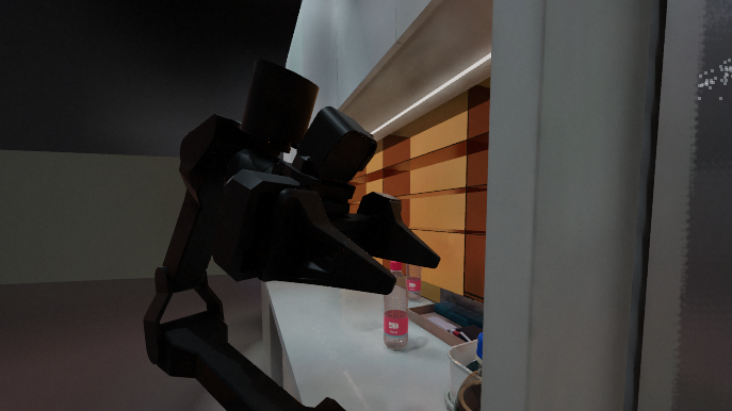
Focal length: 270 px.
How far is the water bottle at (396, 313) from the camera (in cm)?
67.3
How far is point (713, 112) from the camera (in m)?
0.086
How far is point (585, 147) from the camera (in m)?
0.092
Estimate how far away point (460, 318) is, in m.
0.805
